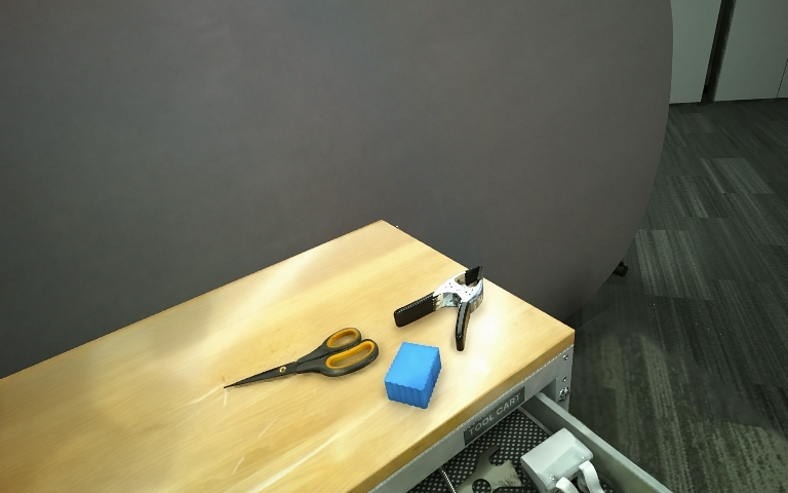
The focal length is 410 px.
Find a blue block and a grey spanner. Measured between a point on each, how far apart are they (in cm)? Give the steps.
Blue block: at (422, 361), depth ≈ 45.5 cm
Grey spanner: at (495, 481), depth ≈ 47.8 cm
Gap in the image plane ≈ 16.9 cm
Depth gap = 47.8 - 45.5 = 2.3 cm
Distance = √(gap in the image plane² + depth gap²) = √(16.9² + 2.3²) = 17.1 cm
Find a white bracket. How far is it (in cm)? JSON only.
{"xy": [543, 468], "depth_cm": 45.0}
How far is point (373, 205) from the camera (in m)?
1.064
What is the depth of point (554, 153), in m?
1.364
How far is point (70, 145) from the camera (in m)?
0.704
